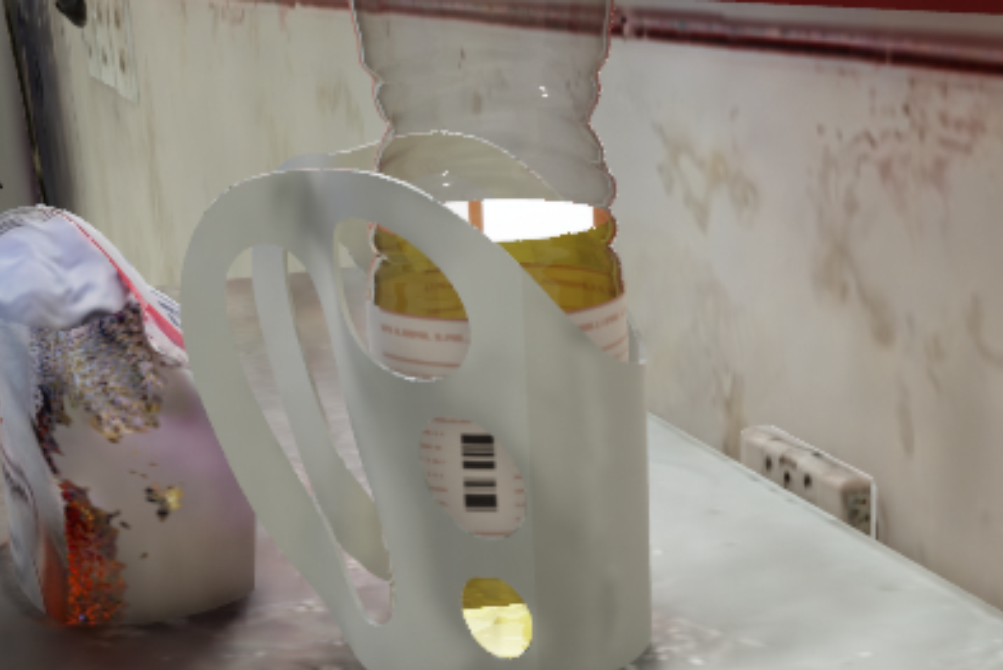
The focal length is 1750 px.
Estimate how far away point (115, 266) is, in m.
0.545
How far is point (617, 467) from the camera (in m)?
0.490
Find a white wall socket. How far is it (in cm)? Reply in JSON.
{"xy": [859, 498], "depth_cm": 63.5}
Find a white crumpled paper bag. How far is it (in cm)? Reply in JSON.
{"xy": [80, 441], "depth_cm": 52.3}
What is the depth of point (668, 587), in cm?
57.4
